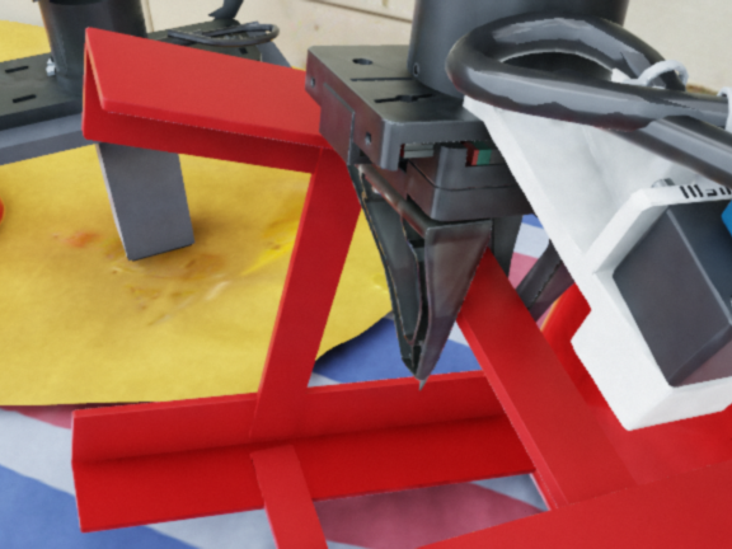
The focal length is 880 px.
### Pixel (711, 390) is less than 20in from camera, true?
Yes.

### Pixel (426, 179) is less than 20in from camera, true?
Yes.

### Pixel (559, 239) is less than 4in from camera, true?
No.

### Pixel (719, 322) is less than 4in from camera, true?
No.

